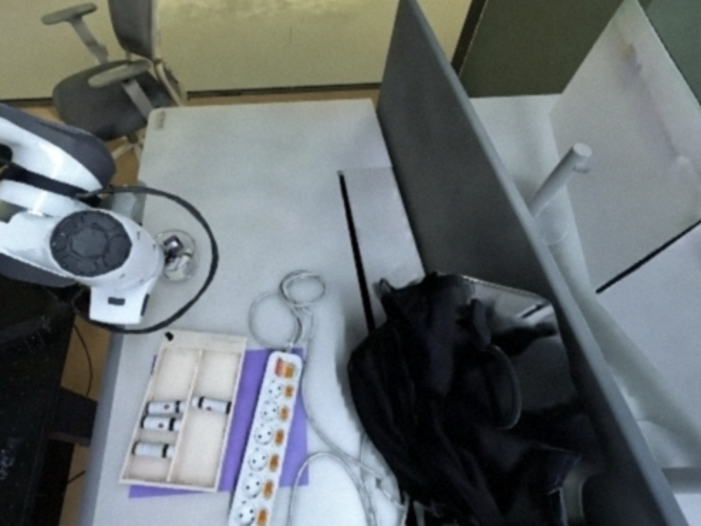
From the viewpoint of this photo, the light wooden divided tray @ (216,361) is 86 cm away.
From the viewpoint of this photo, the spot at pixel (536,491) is 56 cm away.
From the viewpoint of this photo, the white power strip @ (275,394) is 83 cm away.
